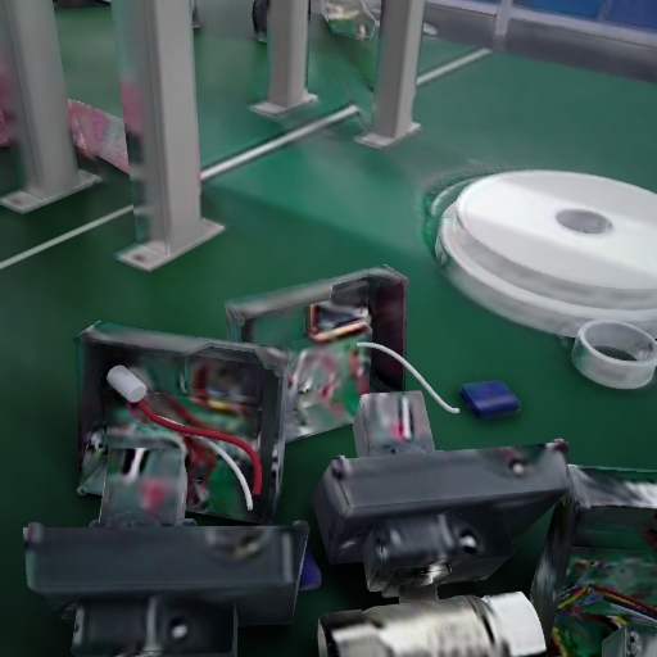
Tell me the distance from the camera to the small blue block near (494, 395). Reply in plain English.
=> Approximately 41 centimetres.
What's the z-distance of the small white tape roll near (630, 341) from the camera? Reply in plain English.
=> The depth is 46 centimetres.
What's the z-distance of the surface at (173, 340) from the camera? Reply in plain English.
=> Approximately 32 centimetres.
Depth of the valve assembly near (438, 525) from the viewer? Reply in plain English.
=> Approximately 28 centimetres.
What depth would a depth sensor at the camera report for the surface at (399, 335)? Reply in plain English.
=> About 39 centimetres.
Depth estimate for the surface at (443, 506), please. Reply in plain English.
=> The depth is 27 centimetres.
